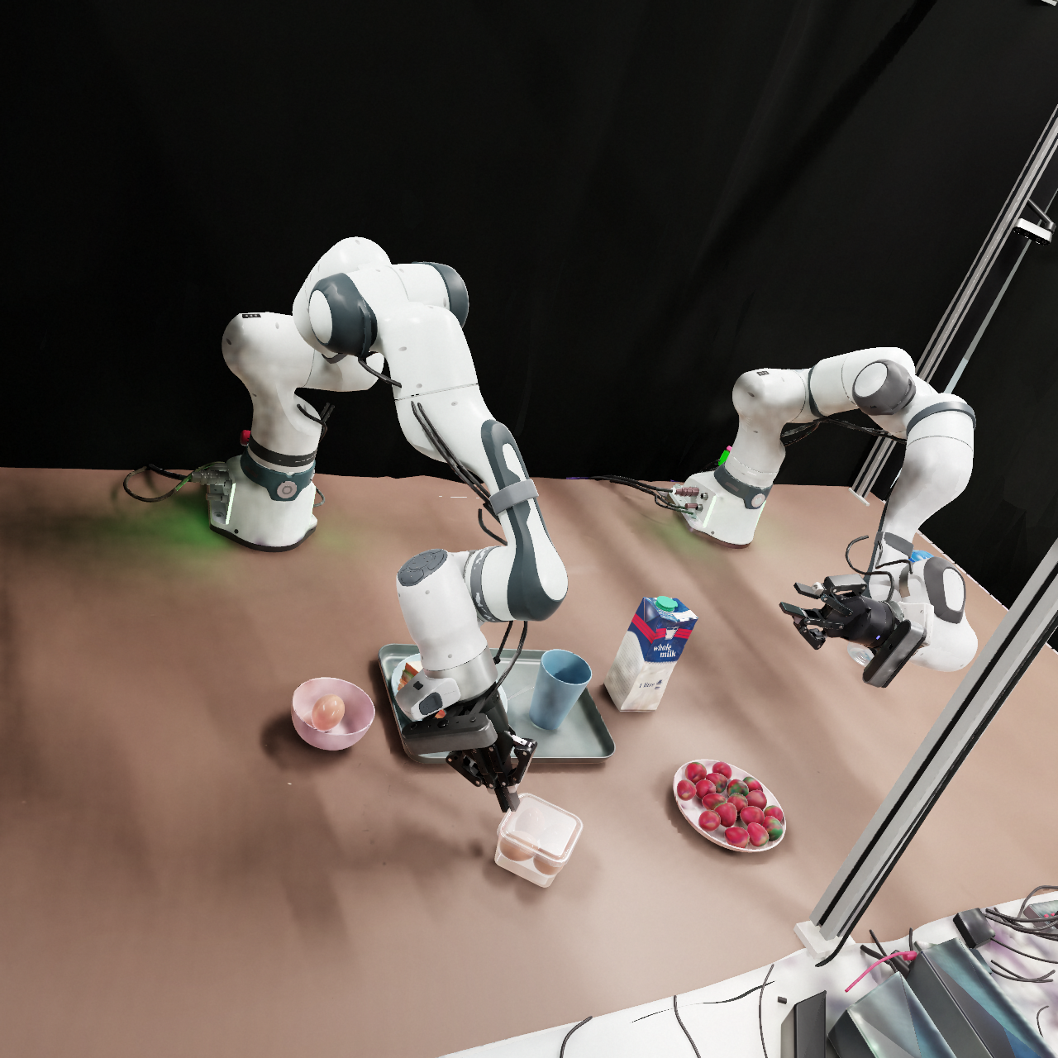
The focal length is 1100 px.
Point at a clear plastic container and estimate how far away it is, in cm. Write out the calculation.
Position in the image: (529, 870)
Edge pixels: (496, 851), (553, 878)
Apparent span = √((553 - 496)² + (878 - 851)²) = 63 px
True span ≈ 8.3 cm
Depth = focal length · true span / apparent span = 1100 · 8.3 / 63 = 144.9 cm
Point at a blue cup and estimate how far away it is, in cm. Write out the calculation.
Position in the image: (567, 670)
Edge pixels: (551, 729), (569, 652)
Apparent span = √((569 - 551)² + (729 - 652)²) = 79 px
True span ≈ 12.3 cm
Depth = focal length · true span / apparent span = 1100 · 12.3 / 79 = 171.3 cm
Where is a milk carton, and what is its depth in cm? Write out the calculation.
Position in the image: (655, 630)
Edge pixels: (621, 642), (674, 666)
Apparent span = √((674 - 621)² + (666 - 642)²) = 58 px
True span ≈ 9.6 cm
Depth = focal length · true span / apparent span = 1100 · 9.6 / 58 = 182.1 cm
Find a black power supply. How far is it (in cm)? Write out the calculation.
Position in the image: (803, 1036)
Edge pixels: (781, 1023), (825, 1024)
Apparent span = √((825 - 781)² + (1024 - 1023)²) = 44 px
True span ≈ 5.6 cm
Depth = focal length · true span / apparent span = 1100 · 5.6 / 44 = 140.0 cm
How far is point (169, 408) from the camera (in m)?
1.930
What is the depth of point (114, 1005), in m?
1.138
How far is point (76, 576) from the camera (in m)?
1.675
